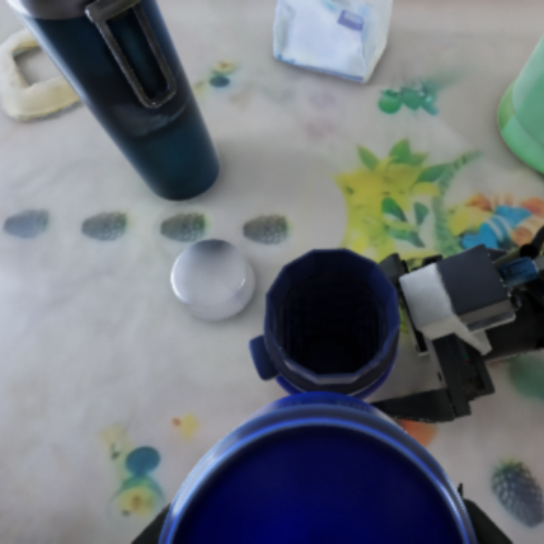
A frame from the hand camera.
(1) Side of the dark teal bottle located at (165, 136) with respect to the end effector: left or right?
Solution: left
(2) how far to the silver bottle cap from the fingertips
Solution: 251 millimeters
(3) How should I move, left or right, to get my gripper in line with the blue drink container located at (346, 312)?
Solution: right
(4) how far ahead of the gripper tips is the dark teal bottle located at (165, 136) along its axis
Solution: 262 millimeters
